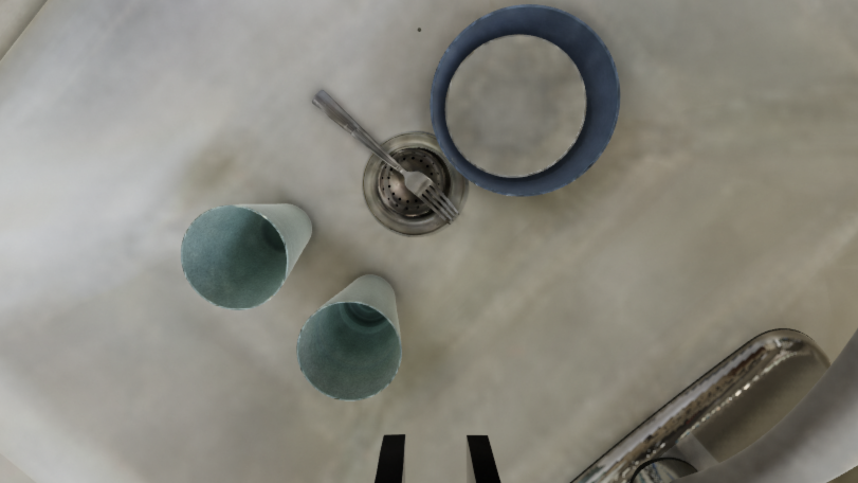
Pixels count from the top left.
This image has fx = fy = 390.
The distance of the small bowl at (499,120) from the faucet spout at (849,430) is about 13.3 inches.
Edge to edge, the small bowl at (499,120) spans 5.4 inches.
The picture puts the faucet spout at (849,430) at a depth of 4.8 inches.
